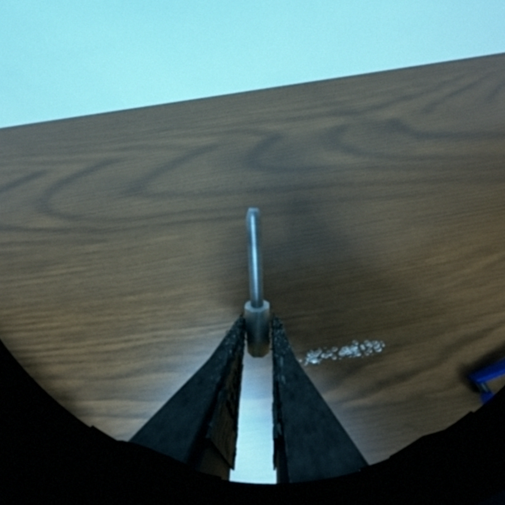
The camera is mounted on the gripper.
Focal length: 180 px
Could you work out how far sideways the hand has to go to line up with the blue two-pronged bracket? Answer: 20.6 cm to the right
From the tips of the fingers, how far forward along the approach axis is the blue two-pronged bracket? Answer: 0.9 cm
